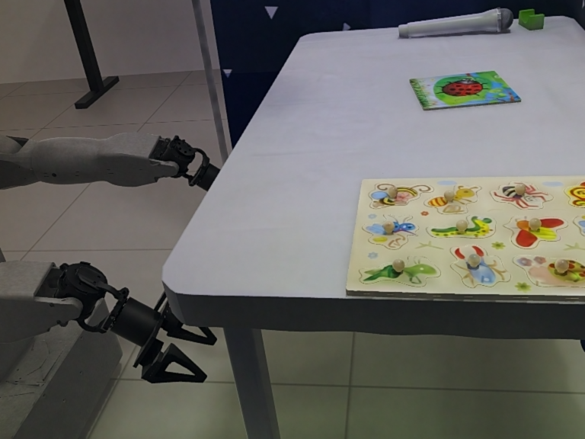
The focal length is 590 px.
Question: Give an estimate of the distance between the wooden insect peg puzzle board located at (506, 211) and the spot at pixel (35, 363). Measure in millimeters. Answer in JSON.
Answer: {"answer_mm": 1052}

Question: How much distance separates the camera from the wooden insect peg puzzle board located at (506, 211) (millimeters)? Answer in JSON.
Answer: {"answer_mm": 644}

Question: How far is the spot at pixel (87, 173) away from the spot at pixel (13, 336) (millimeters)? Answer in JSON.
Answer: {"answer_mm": 517}

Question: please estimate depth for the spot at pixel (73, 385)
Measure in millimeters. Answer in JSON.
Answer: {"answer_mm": 1310}

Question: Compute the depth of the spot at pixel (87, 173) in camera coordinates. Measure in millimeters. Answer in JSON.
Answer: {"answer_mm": 1292}

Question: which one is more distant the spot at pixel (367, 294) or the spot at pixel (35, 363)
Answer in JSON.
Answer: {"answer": "spot at pixel (35, 363)"}

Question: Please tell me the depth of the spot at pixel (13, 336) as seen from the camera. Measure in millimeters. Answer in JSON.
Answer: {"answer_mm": 851}

